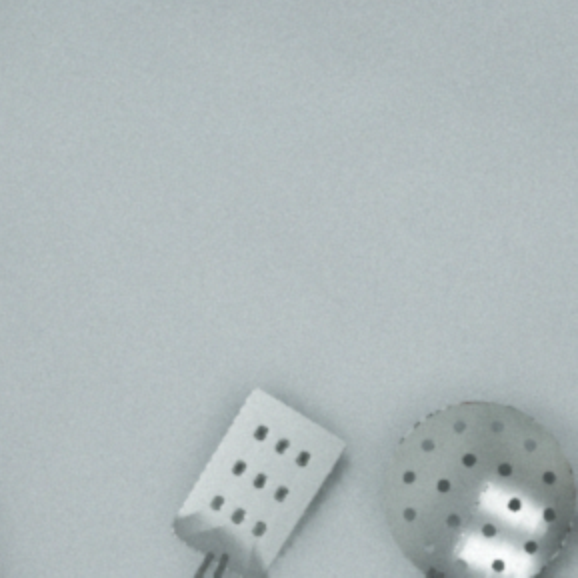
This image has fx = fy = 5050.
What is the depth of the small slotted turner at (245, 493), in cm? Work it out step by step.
Real size ≈ 2.7 cm
Endpoints: (204, 468), (295, 524)
Size in the image = √((295 − 204)² + (524 − 468)²) = 107 px
Distance = focal length × real size ÷ size in the image = 5050 × 2.7 ÷ 107 = 127.4 cm
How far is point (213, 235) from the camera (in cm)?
132.8
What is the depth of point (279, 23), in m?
1.356
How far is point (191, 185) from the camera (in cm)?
133.4
